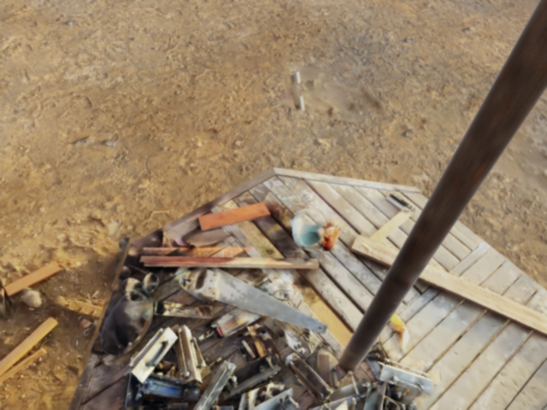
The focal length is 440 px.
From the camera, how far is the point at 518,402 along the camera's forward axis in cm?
128.9

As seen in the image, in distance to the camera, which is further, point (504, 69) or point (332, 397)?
point (332, 397)

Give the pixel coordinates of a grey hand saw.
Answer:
(217,280)

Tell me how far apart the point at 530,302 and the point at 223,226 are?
1089 mm

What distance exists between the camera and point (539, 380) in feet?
4.381

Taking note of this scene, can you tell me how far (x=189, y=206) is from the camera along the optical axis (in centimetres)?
244.6

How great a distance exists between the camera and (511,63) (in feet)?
1.691

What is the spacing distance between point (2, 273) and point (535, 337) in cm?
226.9

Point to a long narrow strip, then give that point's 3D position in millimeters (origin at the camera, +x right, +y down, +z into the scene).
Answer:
(179,263), at (-309, 192, 1435)

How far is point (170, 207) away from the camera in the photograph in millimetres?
2428

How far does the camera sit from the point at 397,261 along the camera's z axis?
86.1 centimetres

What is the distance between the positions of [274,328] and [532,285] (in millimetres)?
933

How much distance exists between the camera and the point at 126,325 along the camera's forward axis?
126.3cm

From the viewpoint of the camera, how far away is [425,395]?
50.23 inches

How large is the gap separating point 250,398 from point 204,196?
1.463m

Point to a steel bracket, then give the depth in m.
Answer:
(373,395), 1.218 m

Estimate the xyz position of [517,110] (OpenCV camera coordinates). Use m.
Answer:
(0.300, -0.116, 0.539)

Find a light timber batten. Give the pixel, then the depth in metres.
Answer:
[511,312], 1.437 metres

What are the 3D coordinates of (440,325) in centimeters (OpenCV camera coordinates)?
(53.8, 39.0, 141.2)

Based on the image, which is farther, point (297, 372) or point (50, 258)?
point (50, 258)

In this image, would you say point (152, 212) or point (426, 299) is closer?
point (426, 299)
